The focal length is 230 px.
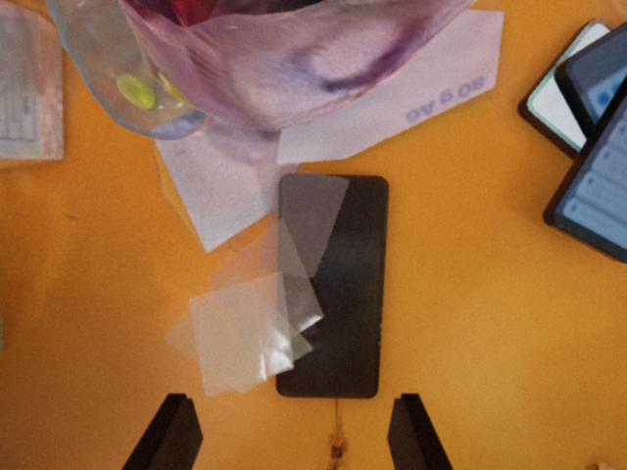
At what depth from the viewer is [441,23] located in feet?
0.346

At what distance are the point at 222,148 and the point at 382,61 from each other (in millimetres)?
118

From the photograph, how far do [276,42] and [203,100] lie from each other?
0.217 ft

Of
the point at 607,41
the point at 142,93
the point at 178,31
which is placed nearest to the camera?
the point at 178,31

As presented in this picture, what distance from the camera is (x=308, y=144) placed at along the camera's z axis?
16.6 cm

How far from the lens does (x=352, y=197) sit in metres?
0.163

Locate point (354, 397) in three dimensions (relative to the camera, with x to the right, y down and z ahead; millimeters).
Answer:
(31, 123, 176)

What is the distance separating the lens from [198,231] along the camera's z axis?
17.3cm

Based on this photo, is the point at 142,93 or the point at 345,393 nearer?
the point at 142,93

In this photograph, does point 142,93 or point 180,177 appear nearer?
point 142,93

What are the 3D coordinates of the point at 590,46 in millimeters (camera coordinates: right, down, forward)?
(180, -123, 151)

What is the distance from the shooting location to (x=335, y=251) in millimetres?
166

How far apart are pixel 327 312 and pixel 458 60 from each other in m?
0.201

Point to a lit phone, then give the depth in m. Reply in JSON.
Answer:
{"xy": [604, 61], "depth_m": 0.152}

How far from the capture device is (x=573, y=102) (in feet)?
0.514

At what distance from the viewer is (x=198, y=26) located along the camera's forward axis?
0.263 feet

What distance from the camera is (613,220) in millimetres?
150

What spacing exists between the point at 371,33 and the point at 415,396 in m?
0.146

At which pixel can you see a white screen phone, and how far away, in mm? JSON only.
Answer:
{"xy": [539, 108], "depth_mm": 162}
